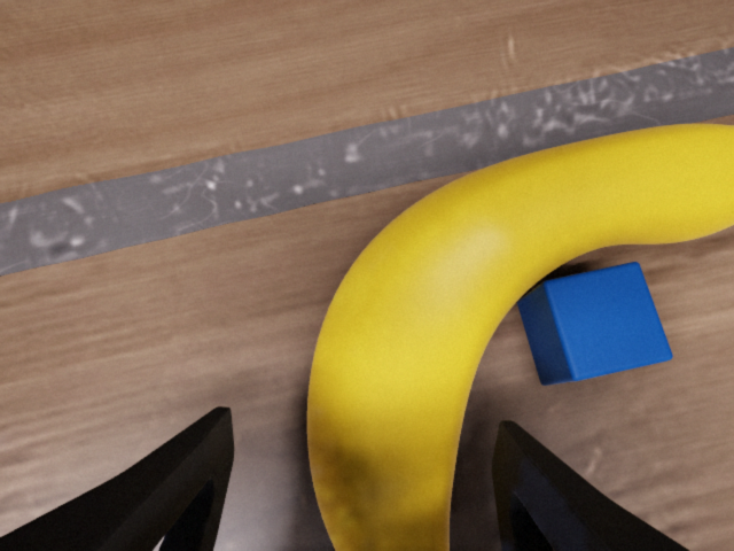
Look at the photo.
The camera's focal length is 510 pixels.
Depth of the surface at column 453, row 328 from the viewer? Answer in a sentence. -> Along the camera's viewing axis, the surface at column 453, row 328 is 12.2 cm out.
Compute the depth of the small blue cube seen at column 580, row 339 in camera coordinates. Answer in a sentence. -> The distance between the lens and the small blue cube seen at column 580, row 339 is 12.4 cm.
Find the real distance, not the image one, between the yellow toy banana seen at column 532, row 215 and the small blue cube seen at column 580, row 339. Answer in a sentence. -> The distance of the yellow toy banana seen at column 532, row 215 from the small blue cube seen at column 580, row 339 is about 3.2 cm.
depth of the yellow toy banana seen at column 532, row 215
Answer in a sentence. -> From the viewpoint of this photo, the yellow toy banana seen at column 532, row 215 is 12.1 cm away.
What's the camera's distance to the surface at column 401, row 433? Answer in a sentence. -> From the lens, the surface at column 401, row 433 is about 11.2 cm away.
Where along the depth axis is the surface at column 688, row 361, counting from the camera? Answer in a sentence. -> The surface at column 688, row 361 lies at roughly 14.8 cm from the camera.
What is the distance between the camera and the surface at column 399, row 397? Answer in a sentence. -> From the viewpoint of this photo, the surface at column 399, row 397 is 11.5 cm away.
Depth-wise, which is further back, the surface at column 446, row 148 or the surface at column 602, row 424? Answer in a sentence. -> Of the surface at column 446, row 148 and the surface at column 602, row 424, the one with the larger depth is the surface at column 446, row 148.
